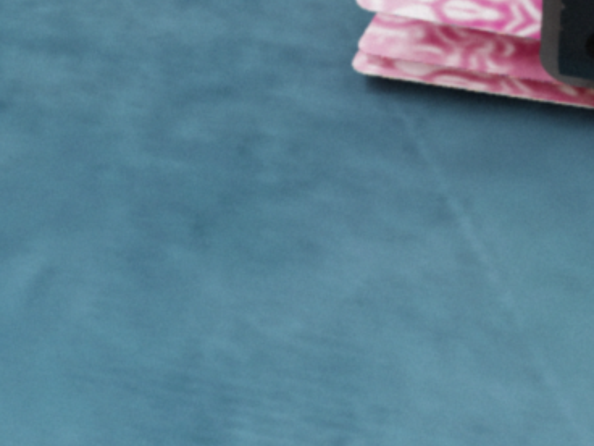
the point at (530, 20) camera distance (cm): 23.8
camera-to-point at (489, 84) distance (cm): 24.8
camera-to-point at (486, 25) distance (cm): 23.9
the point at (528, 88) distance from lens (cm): 24.7
